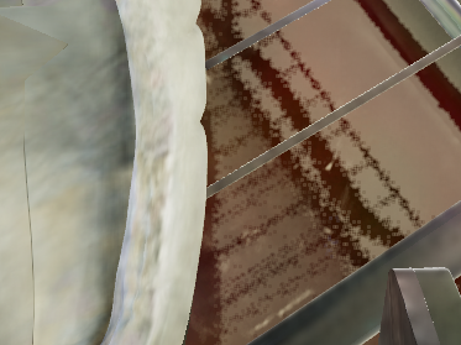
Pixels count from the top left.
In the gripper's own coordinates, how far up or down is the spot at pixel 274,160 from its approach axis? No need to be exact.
0.10 meters down
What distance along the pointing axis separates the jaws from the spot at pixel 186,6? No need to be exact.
about 0.05 meters
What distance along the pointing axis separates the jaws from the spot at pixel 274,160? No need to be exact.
about 0.20 meters
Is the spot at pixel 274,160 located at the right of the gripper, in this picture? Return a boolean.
true
